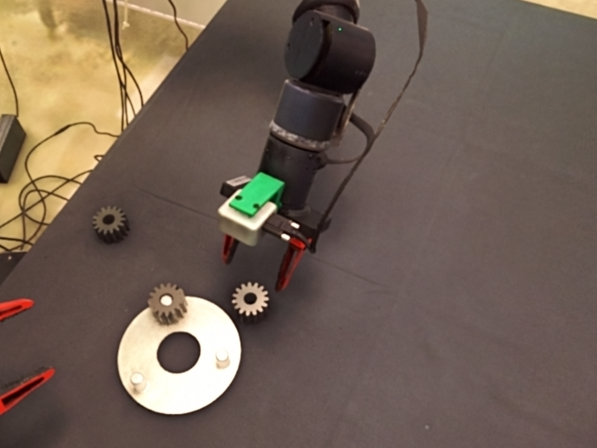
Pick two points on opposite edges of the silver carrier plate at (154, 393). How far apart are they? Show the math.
Real size ≈ 13.7 cm
Opposite edges: (119, 375), (239, 340)
Size in pixels = sqrt((239 - 119)^2 + (375 - 340)^2) = 125 px
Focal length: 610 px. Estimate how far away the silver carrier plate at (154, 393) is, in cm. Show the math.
Depth = focal length * real size / size in pixels = 610 * 13.7 / 125 = 66.9 cm
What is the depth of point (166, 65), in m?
2.219
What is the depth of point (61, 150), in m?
2.044
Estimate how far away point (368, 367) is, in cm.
66.5
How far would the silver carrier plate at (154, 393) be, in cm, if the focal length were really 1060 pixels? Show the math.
Depth = focal length * real size / size in pixels = 1060 * 13.7 / 125 = 116.2 cm
